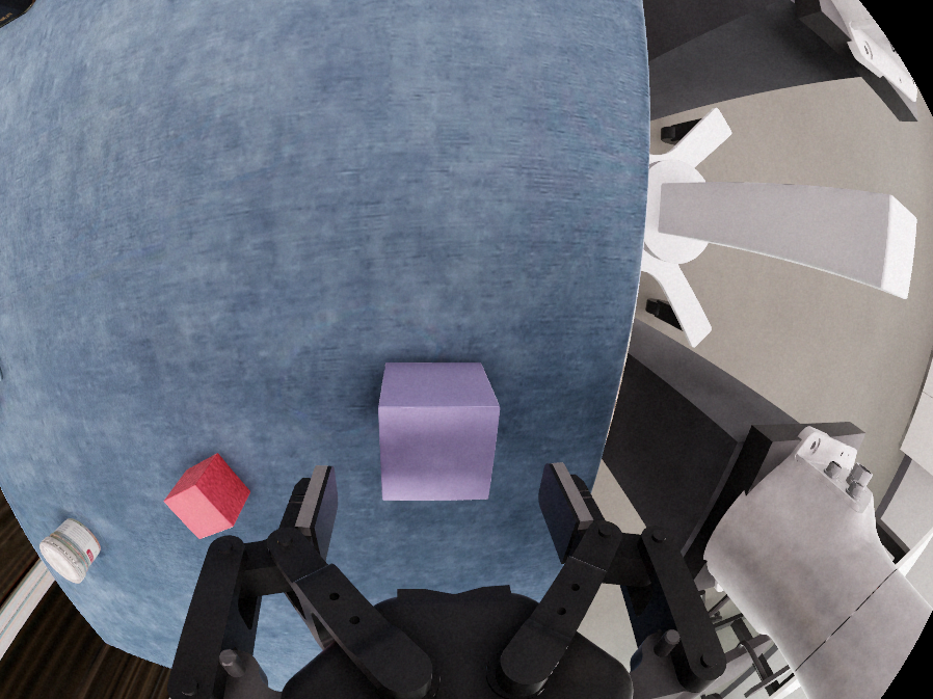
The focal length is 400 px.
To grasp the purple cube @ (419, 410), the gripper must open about 50 millimeters.
